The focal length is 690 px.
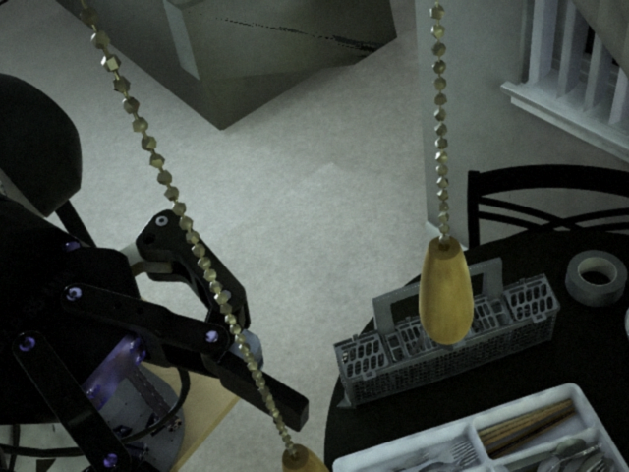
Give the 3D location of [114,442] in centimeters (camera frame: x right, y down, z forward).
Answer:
(-7.0, 7.2, 24.2)

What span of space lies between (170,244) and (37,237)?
0.172ft

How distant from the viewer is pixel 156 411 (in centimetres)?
117.4

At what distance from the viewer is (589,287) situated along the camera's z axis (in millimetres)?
1485

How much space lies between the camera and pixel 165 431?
46.25 inches

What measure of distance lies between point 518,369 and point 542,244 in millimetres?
347

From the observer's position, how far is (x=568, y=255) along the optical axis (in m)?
1.61

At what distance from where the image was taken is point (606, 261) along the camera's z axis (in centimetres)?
152.3

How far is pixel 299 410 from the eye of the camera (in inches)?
9.95

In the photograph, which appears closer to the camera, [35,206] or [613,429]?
[35,206]

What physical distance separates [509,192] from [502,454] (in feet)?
3.28

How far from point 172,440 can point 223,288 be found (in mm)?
965

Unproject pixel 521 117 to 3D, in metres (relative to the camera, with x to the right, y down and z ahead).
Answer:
(0.560, -0.321, 1.884)

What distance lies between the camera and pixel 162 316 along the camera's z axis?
0.27 meters

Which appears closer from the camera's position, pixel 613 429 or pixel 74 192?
pixel 74 192

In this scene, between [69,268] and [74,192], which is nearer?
[69,268]

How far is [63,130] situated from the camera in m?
0.43
